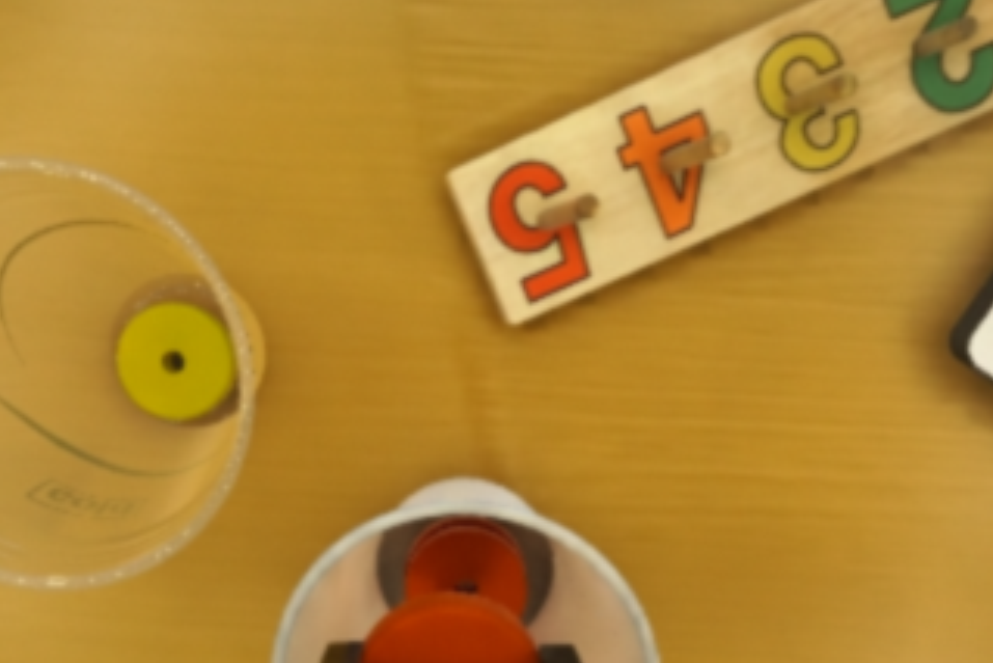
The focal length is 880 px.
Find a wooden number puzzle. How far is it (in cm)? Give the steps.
Location: (922, 32)
Endpoints: (766, 21), (838, 180)
Size in the image = sqrt((838 - 766)^2 + (180 - 21)^2) = 175 px
Actual size: about 5.3 cm
Distance = focal length * actual size / size in the image = 880 * 5.3 / 175 = 26.7 cm
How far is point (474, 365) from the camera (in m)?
0.296
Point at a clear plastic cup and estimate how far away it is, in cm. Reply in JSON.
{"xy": [82, 480], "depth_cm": 24.5}
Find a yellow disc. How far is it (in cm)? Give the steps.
Location: (197, 337)
Endpoints: (177, 301), (177, 419)
Size in the image = 419 - 301 = 118 px
Actual size: about 3.8 cm
Distance = focal length * actual size / size in the image = 880 * 3.8 / 118 = 28.3 cm
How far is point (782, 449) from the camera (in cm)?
29.9
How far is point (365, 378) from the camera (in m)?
0.298
